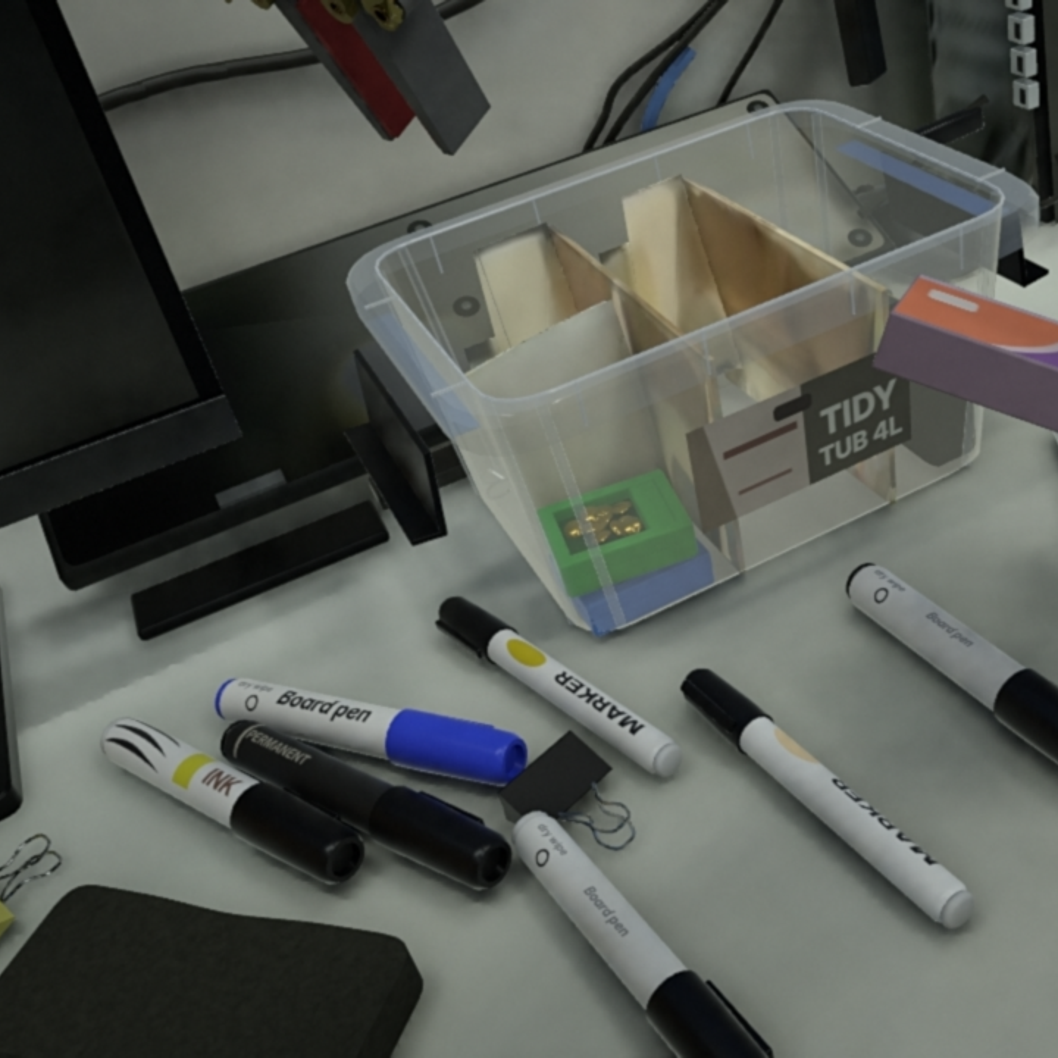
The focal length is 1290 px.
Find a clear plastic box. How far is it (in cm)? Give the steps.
Position in the image: (657, 470)
Edges: (458, 457), (1031, 187)
Apparent span = √((1031 - 458)² + (457 - 187)²) = 633 px
True span ≈ 23.5 cm
Depth = focal length · true span / apparent span = 1290 · 23.5 / 633 = 47.9 cm
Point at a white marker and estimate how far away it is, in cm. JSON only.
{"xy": [363, 723], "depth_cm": 46.0}
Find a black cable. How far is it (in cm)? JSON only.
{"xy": [207, 72], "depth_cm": 59.0}
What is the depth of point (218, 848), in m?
0.45
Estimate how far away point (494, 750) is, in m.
0.43
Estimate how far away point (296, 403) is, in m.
0.59
